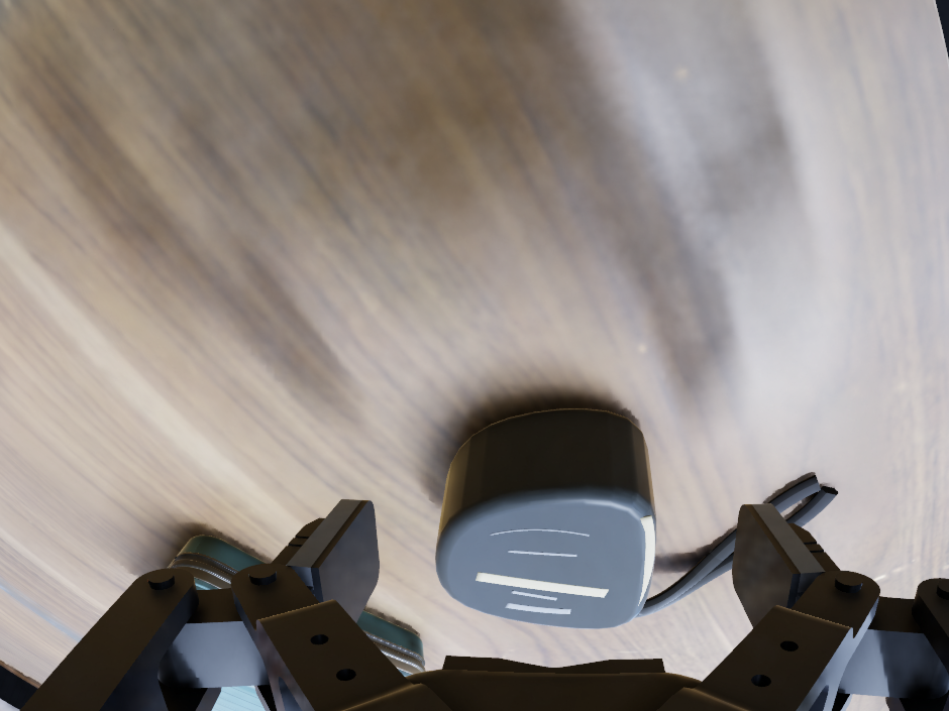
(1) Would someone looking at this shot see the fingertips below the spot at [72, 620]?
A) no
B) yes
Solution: A
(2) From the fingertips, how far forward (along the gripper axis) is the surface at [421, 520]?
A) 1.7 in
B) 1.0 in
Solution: A
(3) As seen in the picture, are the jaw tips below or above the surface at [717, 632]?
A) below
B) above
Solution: B
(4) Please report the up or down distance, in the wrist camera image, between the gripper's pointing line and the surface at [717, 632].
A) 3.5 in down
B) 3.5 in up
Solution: A
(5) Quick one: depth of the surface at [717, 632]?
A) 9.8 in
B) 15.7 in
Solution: A
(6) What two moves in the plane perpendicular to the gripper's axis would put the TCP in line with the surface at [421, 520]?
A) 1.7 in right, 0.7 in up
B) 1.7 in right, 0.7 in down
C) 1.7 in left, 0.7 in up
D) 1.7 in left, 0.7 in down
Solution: D
